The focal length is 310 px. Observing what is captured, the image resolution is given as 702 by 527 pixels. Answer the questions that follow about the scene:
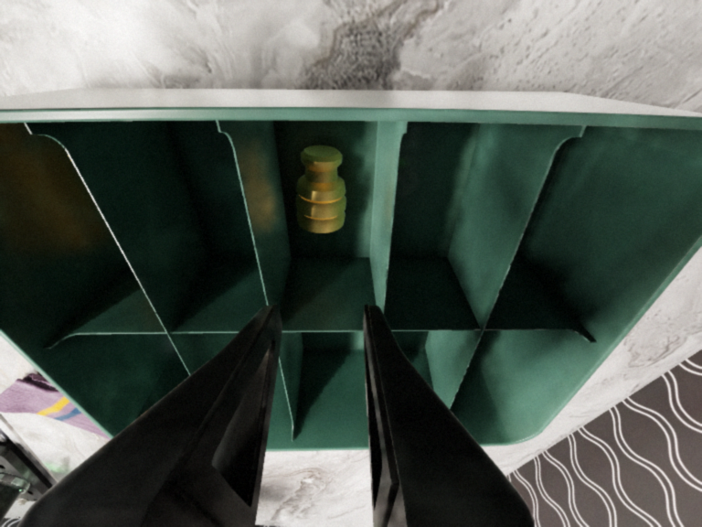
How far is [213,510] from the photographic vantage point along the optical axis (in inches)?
2.73

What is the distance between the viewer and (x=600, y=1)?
0.470 ft

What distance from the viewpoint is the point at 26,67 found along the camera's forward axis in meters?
0.157

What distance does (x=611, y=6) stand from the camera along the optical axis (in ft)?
0.474

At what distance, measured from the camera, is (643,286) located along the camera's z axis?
0.473 ft

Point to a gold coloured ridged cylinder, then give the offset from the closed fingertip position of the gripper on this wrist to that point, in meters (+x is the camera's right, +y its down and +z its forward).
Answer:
[319, 201], offset (-0.005, -0.055, 0.042)

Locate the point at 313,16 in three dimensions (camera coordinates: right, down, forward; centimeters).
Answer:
(-1.7, -11.5, 14.6)

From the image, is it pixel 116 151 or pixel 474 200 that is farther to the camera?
pixel 474 200

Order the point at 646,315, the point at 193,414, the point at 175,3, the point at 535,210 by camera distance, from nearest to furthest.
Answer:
the point at 193,414 → the point at 175,3 → the point at 535,210 → the point at 646,315

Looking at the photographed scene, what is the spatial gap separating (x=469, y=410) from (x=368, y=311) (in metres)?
0.192

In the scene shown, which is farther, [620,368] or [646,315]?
[620,368]

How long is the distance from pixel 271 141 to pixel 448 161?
10.2 centimetres

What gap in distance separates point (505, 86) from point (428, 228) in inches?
3.52

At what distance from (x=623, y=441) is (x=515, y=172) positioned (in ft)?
1.486

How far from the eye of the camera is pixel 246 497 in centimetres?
9.5

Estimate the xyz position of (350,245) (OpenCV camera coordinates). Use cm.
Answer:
(0.0, -1.3, 22.1)

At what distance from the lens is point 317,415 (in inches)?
9.81

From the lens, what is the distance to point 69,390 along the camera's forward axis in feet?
0.588
